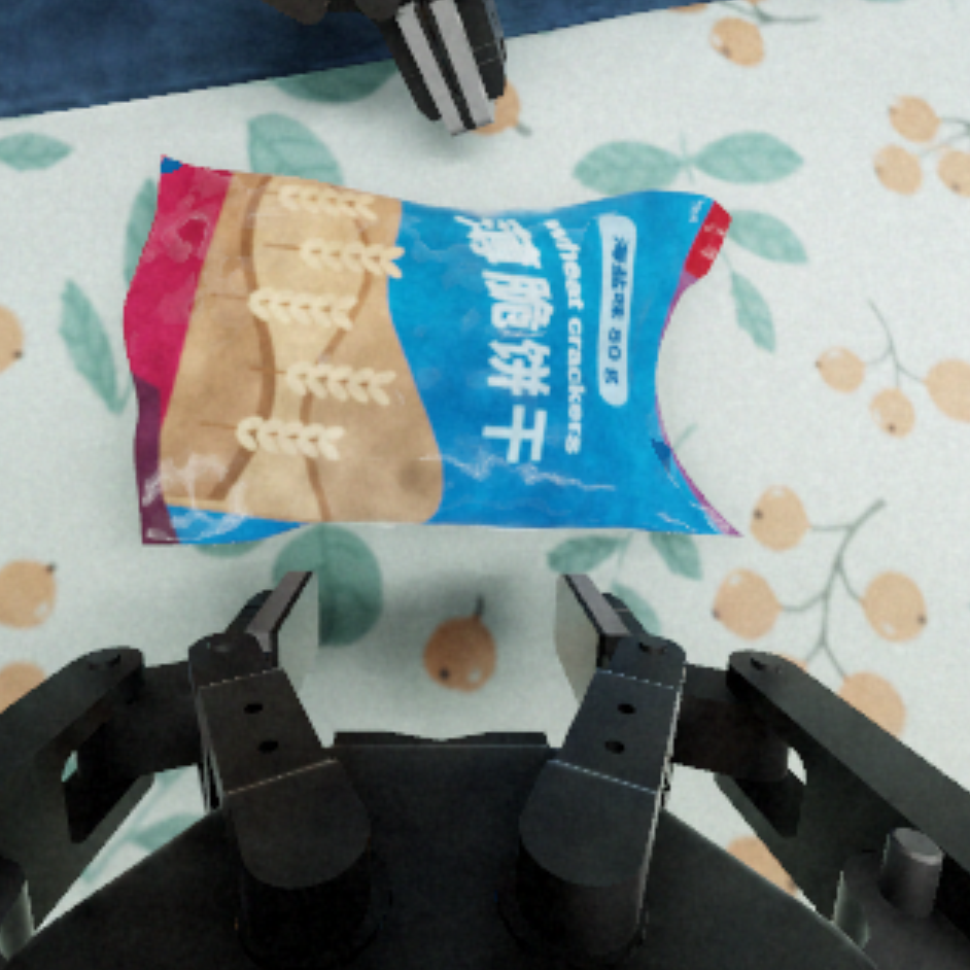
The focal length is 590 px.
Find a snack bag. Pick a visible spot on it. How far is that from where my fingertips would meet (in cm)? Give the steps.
Where the fingertips would meet: pixel (437, 610), depth ≈ 15.3 cm
Snack bag: pixel (492, 319), depth ≈ 15.4 cm
Forward = object depth − fingertip depth = 15.4 − 15.3 = 0.1 cm
Right of the fingertips ≈ 1.4 cm
Down from the fingertips ≈ -7.5 cm
Distance = √(forward² + right² + down²) = √(0.1² + 1.4² + (-7.5)²) = 7.6 cm
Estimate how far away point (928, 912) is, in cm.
6.5
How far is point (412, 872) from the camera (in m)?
0.062
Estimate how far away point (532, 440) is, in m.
0.153
